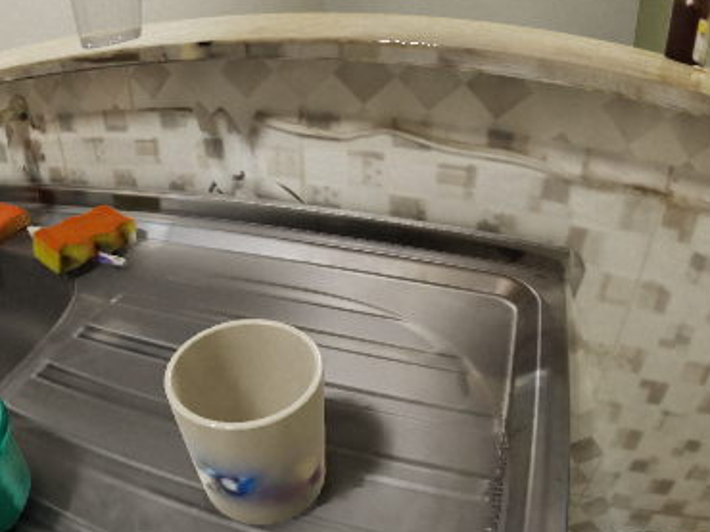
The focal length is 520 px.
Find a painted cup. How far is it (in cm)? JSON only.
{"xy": [271, 377], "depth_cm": 29.2}
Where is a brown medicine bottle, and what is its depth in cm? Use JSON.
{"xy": [697, 14], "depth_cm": 38.0}
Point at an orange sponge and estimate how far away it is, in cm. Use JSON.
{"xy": [87, 233], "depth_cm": 47.2}
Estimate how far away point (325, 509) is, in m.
0.276
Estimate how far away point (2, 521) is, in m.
0.235
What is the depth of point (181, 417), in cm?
22.0
